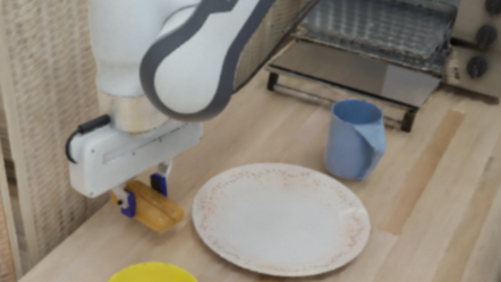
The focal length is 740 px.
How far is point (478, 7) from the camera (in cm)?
129.1
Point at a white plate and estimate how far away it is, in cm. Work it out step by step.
Pixel: (315, 228)
Edges: (192, 219), (369, 219)
Span in the image = 369 − 192 = 177 px
Real span ≈ 25.1 cm
Distance = focal length × real span ÷ span in the image = 740 × 25.1 ÷ 177 = 104.9 cm
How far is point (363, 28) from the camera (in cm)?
134.3
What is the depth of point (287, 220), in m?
1.07
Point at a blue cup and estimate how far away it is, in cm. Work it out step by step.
Pixel: (348, 153)
Edges: (351, 178), (362, 99)
Span in the image = √((362 − 351)² + (178 − 99)²) = 80 px
Real span ≈ 12.5 cm
Distance = focal length × real span ÷ span in the image = 740 × 12.5 ÷ 80 = 115.6 cm
